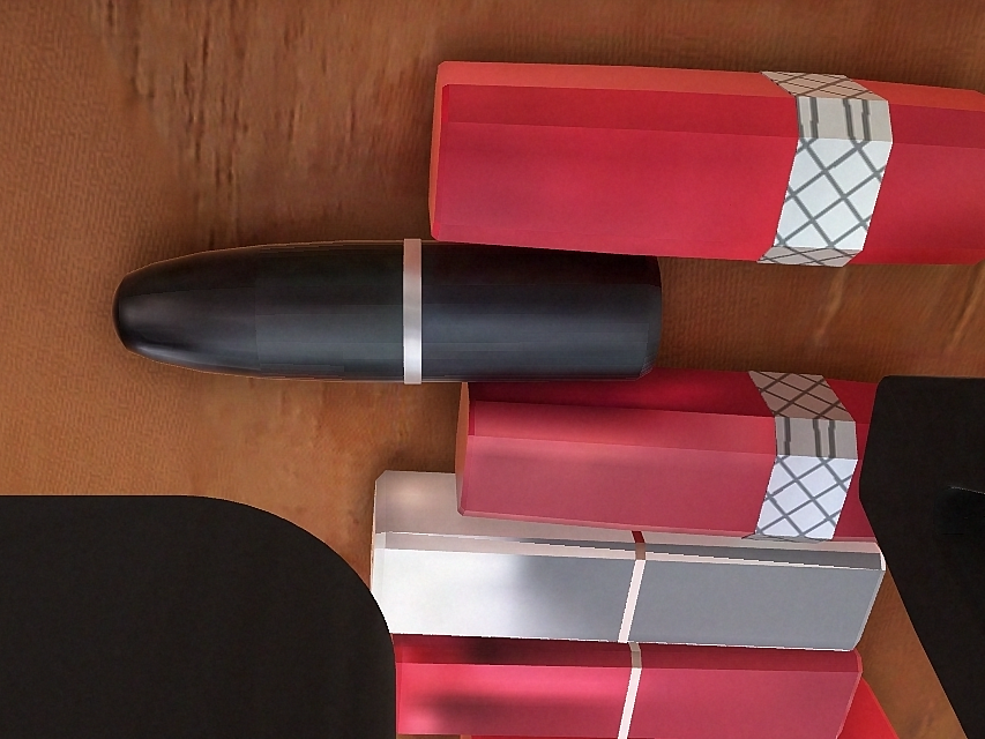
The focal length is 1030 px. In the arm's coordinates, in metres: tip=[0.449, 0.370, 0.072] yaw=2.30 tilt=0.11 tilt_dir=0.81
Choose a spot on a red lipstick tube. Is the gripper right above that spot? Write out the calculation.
Red lipstick tube: at (561, 176)
Where the gripper would land: (399, 310)
Error right in the picture: about 0.019 m
Error up in the picture: about 0.019 m
Picture right, in the arm's axes = (cos(yaw), sin(yaw)) = (cos(2.30), sin(2.30)) = (-0.666, 0.746)
Picture up, in the arm's axes = (-sin(yaw), cos(yaw)) = (-0.746, -0.666)
Move = error right * picture right + error up * picture up = 0.019 * (-0.666, 0.746) + 0.019 * (-0.746, -0.666) = (-0.027, 0.002) m
New position = tip + move = (0.449, 0.370) + (-0.027, 0.002) = (0.422, 0.372) m
Distance to move = sqrt((-0.027)^2 + 0.002^2) = 0.027 m
Lined up (within 0.02 m)? 0.027 >= 0.02, so no
